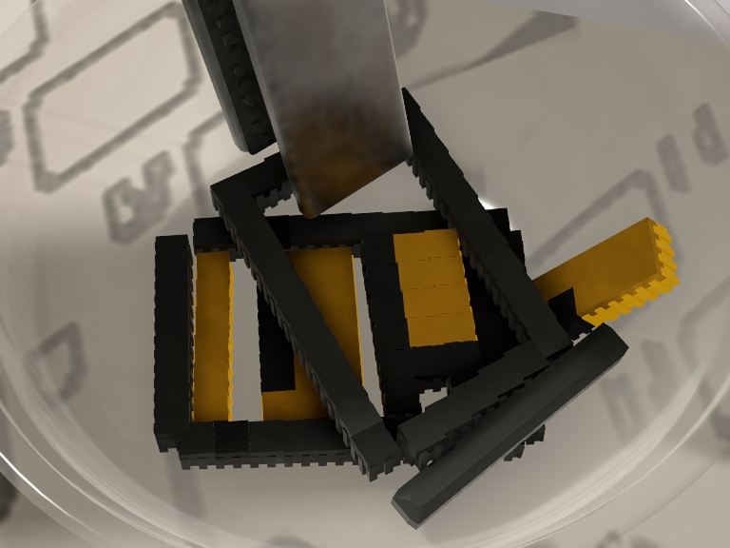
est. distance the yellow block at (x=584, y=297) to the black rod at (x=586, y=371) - 2 cm
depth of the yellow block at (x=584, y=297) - 30 cm
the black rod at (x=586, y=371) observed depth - 29 cm
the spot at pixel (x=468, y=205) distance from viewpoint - 31 cm
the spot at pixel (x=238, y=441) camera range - 28 cm
